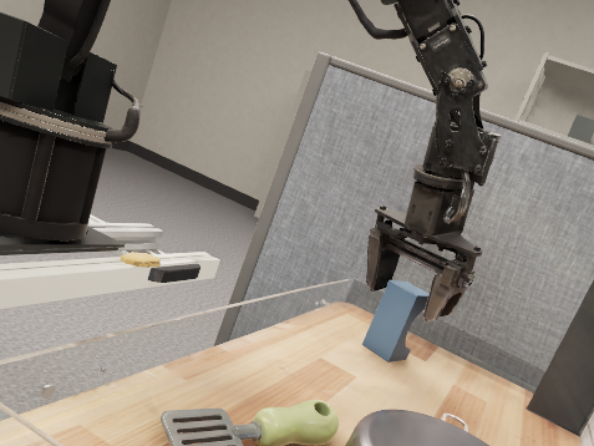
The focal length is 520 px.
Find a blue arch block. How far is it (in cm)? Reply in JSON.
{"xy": [396, 313], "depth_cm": 42.5}
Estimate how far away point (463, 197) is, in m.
0.35
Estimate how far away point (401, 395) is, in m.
0.38
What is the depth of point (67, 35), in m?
0.35
